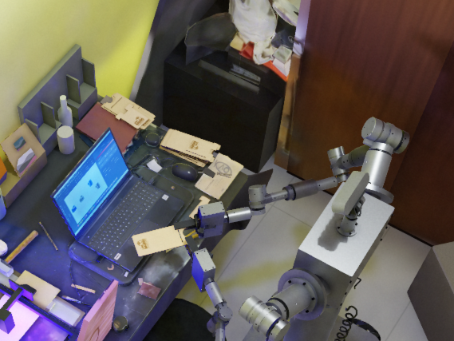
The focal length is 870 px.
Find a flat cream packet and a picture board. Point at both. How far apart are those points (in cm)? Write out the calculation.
Flat cream packet: pixel (223, 161), depth ≈ 333.1 cm
Picture board: pixel (25, 143), depth ≈ 320.3 cm
Gap in the image plane ≈ 74.0 cm
Depth gap = 333.1 - 320.3 = 12.8 cm
Straight-line distance = √(gap in the image plane² + depth gap²) = √(74.0² + 12.8²) = 75.1 cm
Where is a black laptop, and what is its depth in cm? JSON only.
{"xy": [98, 177], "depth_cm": 315.4}
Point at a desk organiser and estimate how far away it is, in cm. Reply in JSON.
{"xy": [47, 103], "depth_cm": 328.3}
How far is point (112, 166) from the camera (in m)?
3.197
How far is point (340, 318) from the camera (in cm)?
355.5
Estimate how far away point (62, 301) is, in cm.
306.2
